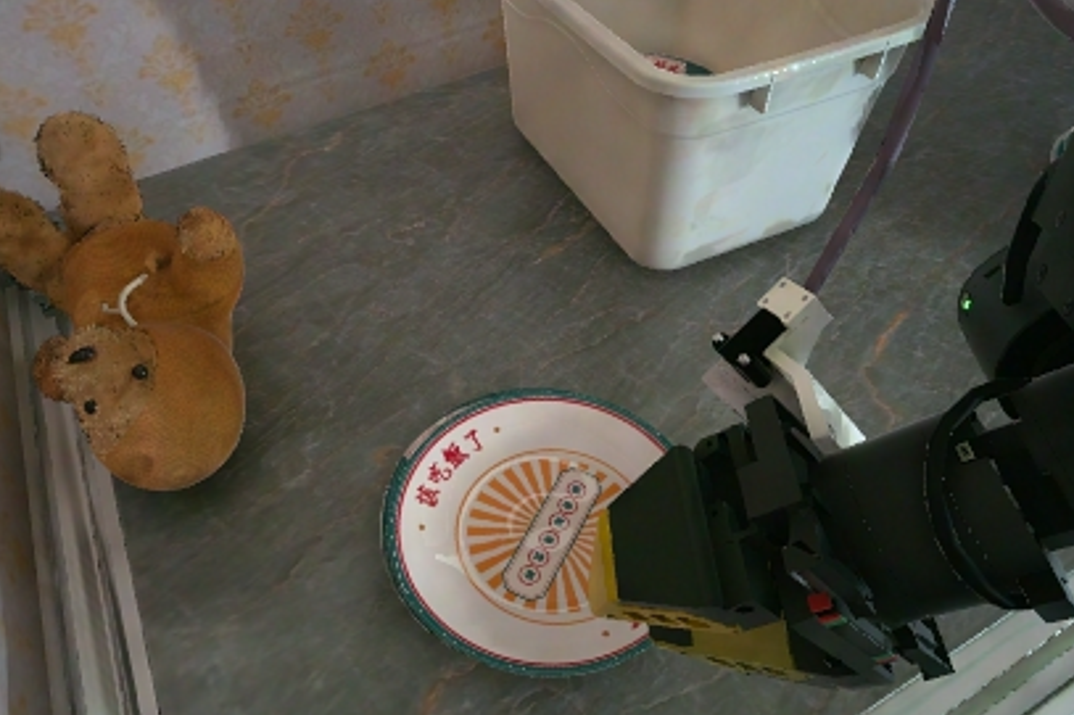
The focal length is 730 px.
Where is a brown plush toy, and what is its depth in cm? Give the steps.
Location: (141, 273)
Endpoints: (37, 387), (213, 211)
Size in pixels = √((213 - 37)² + (387 - 211)²) = 249 px
Actual size ≈ 17.8 cm
Distance from the camera = focal length · actual size / size in pixels = 730 · 17.8 / 249 = 52.2 cm
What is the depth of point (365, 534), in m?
0.459
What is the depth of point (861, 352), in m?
0.531
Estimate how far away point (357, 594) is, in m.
0.433
